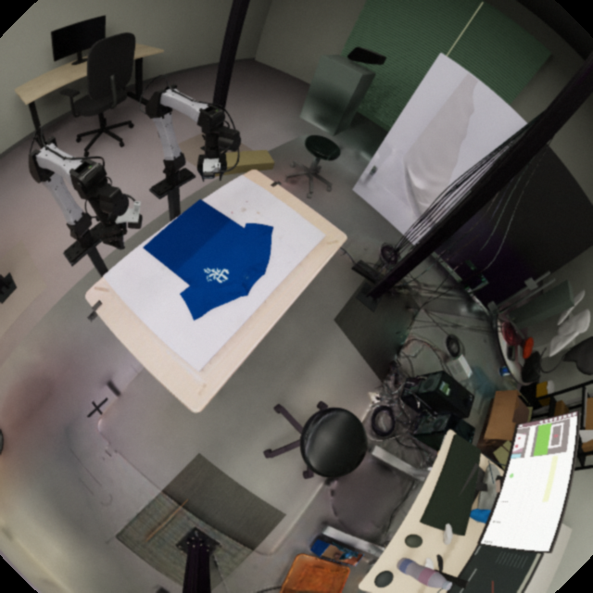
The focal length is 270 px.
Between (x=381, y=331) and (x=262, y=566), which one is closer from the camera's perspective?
(x=262, y=566)

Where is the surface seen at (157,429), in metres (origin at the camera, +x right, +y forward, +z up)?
(-0.741, 1.190, -0.707)

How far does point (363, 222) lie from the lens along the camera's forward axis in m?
2.333

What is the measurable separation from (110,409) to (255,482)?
0.884 metres

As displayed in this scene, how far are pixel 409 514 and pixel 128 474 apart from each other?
1.366 meters

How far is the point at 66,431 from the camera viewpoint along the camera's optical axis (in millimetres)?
984

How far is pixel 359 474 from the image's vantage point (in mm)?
1388

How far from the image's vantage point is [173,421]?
1.240 meters

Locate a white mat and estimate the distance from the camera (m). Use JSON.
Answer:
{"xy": [157, 309], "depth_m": 0.824}

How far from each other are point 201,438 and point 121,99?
107.58 inches

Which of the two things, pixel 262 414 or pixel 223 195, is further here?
pixel 262 414

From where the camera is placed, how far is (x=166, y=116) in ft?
2.495

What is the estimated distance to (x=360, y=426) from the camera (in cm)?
109.7

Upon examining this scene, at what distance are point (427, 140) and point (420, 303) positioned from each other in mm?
1329

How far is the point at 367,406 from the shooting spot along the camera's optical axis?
1.604 metres

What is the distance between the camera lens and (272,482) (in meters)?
1.246

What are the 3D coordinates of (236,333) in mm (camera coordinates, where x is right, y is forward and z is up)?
(-203, 899, -124)
